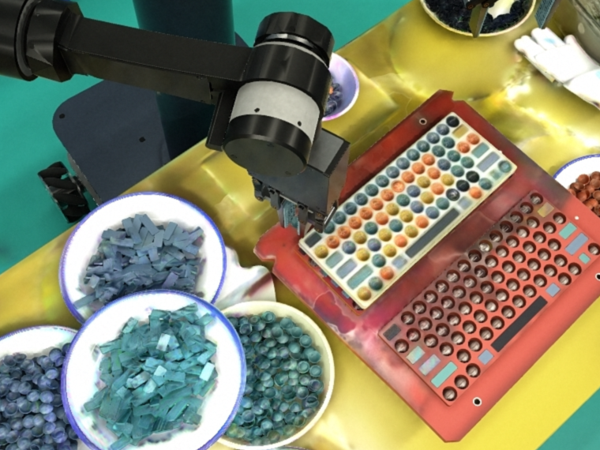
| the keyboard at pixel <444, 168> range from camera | 992 mm |
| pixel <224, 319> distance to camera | 940 mm |
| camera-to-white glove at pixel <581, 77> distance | 1128 mm |
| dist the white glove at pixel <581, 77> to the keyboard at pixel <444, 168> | 302 mm |
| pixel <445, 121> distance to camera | 1016 mm |
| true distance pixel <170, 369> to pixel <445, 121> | 476 mm |
